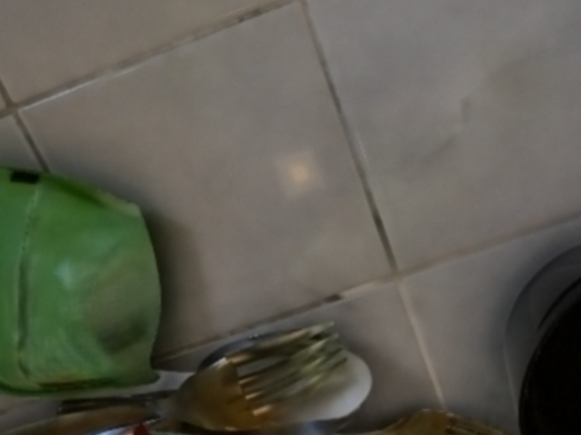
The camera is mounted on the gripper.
What's the z-distance of the metal fork near column 427, row 431 from the camera? A rough figure will do.
20 cm

quick q: the point at column 238, row 59 under 37 cm from the cam? Write 1 for yes and 0 for no.
1

what is distance between the metal fork near column 427, row 431 and the point at column 38, row 168
A rough figure will do.
19 cm

Tell me how far it is between the point at column 499, row 115 and the point at column 238, row 59. A rough figure will do.
10 cm

how far is the point at column 272, row 287 from the point at column 474, row 350 in real life
A rough figure will do.
9 cm

40 cm: is the point at column 272, row 287 farther than that from the camera? Write 1 for yes and 0 for no.
0

What's the distance from my viewpoint to the point at column 499, row 115? A rough figure will do.
17 cm

How far is the point at column 474, row 350 from me, looking through this camera? A rough figure will do.
19 cm

